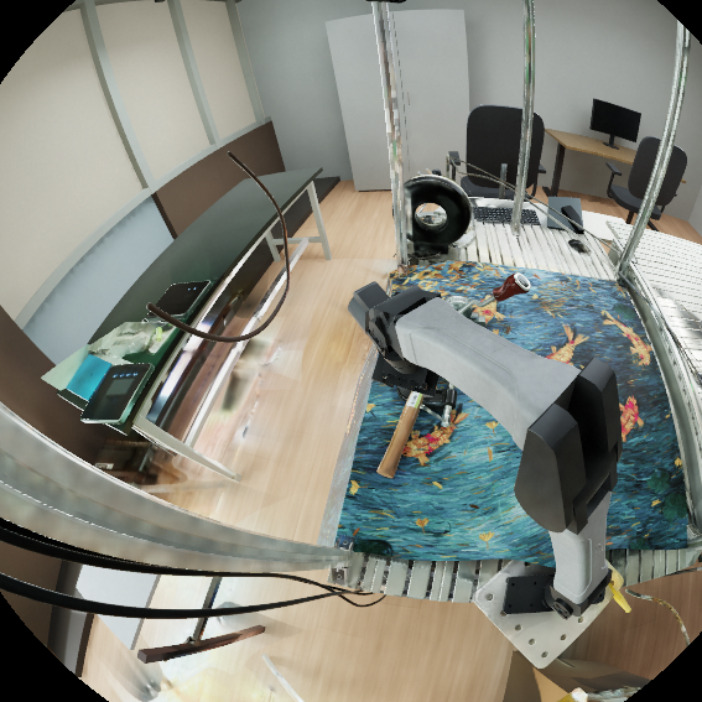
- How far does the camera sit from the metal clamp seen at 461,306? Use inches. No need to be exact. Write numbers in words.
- twenty-seven inches
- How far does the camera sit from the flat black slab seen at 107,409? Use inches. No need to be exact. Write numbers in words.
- thirty inches
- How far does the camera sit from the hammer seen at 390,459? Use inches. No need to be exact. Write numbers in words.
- twenty-one inches
